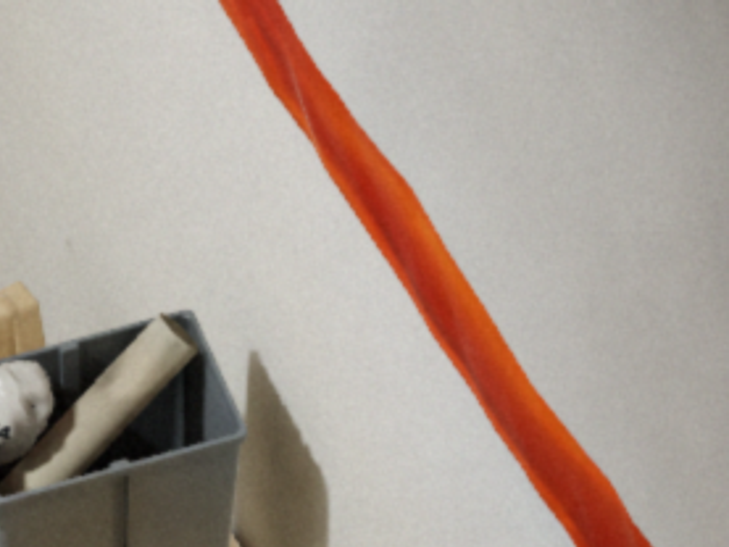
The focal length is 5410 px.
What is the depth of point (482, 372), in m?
3.99
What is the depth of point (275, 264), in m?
4.43
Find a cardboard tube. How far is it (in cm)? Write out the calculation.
Location: (77, 453)
Edges: (77, 400), (116, 436)
Size in pixels = √((116 - 77)² + (436 - 400)²) = 53 px
Physical size ≈ 4.4 cm
Distance from the camera = focal length · physical size / size in pixels = 5410 · 4.4 / 53 = 449.1 cm
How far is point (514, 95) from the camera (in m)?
3.74
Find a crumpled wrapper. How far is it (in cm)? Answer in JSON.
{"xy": [17, 416], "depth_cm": 442.5}
